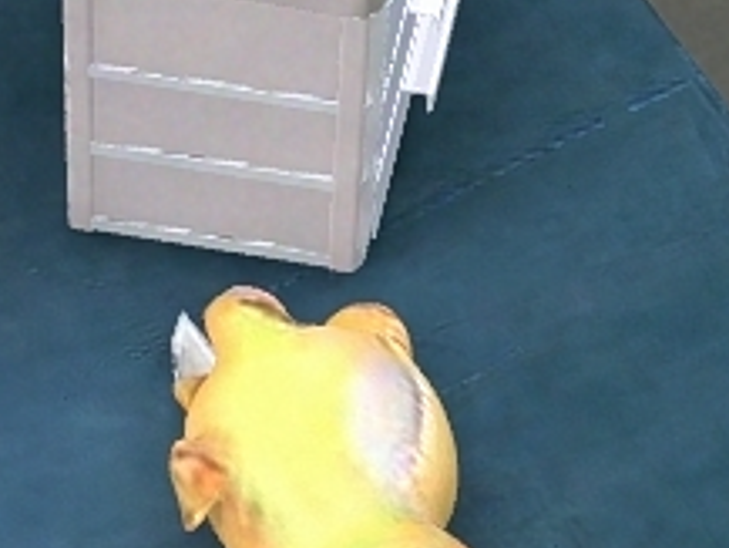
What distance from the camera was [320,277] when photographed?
2.312m

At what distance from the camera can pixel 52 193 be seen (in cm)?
233.5

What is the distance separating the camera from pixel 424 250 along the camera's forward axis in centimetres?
232.0

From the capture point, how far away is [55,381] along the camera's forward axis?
7.478 ft

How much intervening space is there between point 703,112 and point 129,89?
0.981ft

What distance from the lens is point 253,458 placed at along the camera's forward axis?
7.101 ft

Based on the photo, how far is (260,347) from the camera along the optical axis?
2.200m

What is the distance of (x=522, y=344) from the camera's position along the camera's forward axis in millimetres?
2293

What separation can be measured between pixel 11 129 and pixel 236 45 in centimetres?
20.8

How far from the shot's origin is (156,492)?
2.248 m

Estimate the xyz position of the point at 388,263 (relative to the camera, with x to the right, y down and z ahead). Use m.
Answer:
(0.011, -0.005, 2.316)

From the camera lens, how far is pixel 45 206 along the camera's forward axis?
7.647 feet

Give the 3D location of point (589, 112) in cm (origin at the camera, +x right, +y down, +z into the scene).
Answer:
(10.6, -7.6, 236.3)

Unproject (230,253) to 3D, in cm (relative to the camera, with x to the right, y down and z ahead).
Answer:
(-6.2, -0.9, 231.8)
